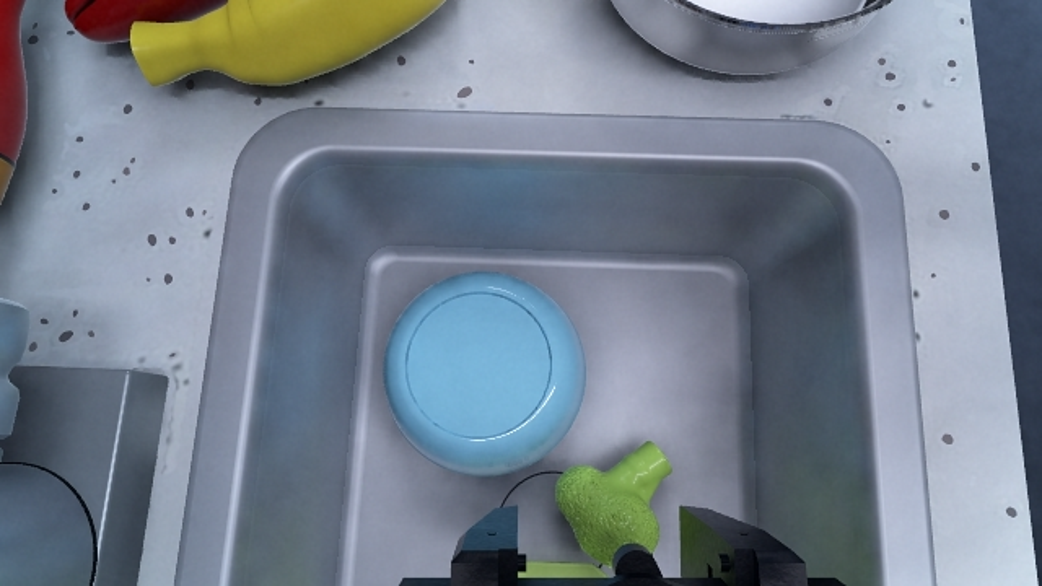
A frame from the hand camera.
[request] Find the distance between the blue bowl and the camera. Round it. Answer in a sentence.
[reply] Relative to the camera, the blue bowl sits at a depth of 22 cm.
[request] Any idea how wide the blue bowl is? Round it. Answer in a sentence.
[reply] To fit around the blue bowl, the fingers should spread 7 cm.
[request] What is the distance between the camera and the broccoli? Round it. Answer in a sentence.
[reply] The z-distance from the camera to the broccoli is 22 cm.
